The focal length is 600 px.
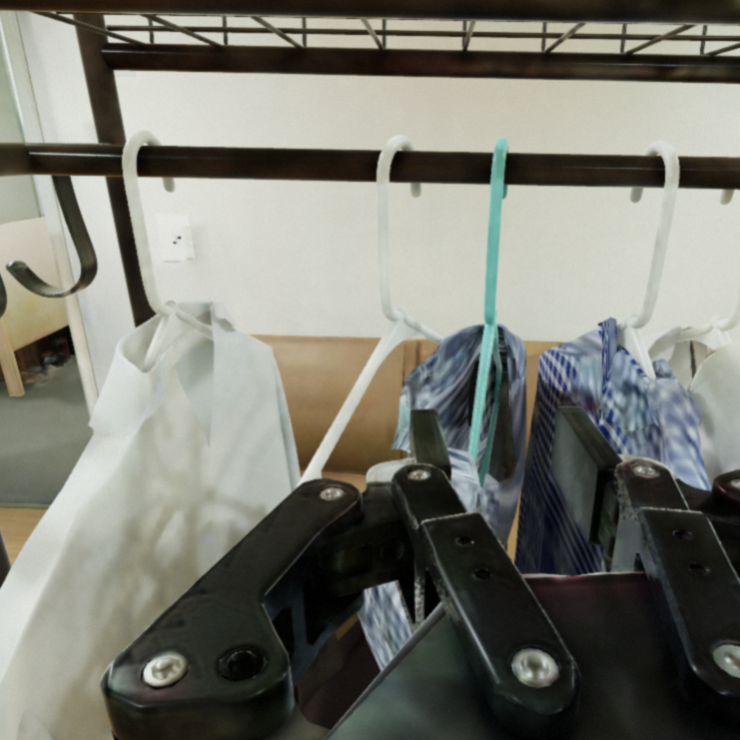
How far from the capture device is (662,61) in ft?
1.30

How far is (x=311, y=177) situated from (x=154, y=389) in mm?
146

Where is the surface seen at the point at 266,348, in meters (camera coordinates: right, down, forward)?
(-0.095, -0.019, 0.566)

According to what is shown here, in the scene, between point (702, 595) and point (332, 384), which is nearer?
point (702, 595)

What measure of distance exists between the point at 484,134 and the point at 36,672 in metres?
1.95

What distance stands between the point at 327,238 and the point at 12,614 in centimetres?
192.6

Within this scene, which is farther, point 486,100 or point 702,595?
point 486,100

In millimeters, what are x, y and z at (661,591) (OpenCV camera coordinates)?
(43, 33, 83)

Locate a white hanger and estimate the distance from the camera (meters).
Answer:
(390, 340), 0.361 meters

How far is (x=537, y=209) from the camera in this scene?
1975 millimetres

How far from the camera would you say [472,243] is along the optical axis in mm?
2037

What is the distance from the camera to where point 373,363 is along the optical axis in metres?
0.35

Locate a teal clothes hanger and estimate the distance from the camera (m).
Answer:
[490, 335], 0.355 m

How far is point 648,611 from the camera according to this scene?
8.6 centimetres

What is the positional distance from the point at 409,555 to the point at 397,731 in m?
0.05

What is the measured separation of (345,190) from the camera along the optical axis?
6.665ft

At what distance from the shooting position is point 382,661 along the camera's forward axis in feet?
0.94

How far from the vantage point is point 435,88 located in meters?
1.90

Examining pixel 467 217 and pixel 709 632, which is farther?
pixel 467 217
